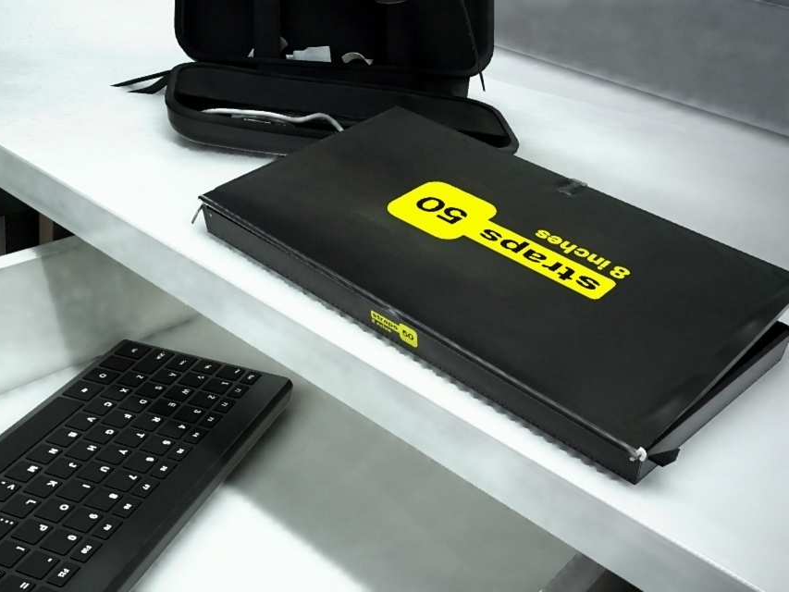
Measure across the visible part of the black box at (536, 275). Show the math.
Actual size ≈ 25.4 cm
Edges: (312, 144), (740, 394)
Size in the image = √((740 - 312)² + (394 - 144)²) = 496 px
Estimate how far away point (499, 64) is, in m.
0.926
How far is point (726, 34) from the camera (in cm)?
85.0
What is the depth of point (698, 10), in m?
0.860
